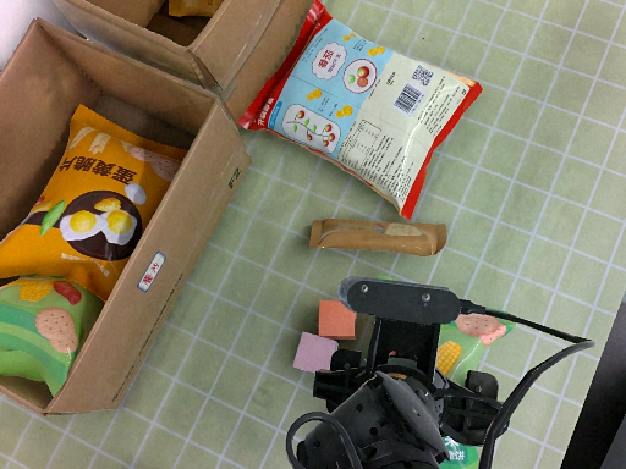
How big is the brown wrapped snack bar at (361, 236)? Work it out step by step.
Real size ≈ 13.8 cm
Edge pixels: (310, 234), (447, 240)
Size in pixels = sqrt((447 - 310)^2 + (240 - 234)^2) = 137 px
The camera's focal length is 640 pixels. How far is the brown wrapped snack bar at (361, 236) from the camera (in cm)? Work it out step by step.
Depth = focal length * real size / size in pixels = 640 * 13.8 / 137 = 64.5 cm
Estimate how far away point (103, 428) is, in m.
0.652
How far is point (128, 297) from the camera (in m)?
0.552
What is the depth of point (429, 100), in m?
0.645
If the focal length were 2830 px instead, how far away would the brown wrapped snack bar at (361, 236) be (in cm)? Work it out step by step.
Depth = focal length * real size / size in pixels = 2830 * 13.8 / 137 = 285.1 cm
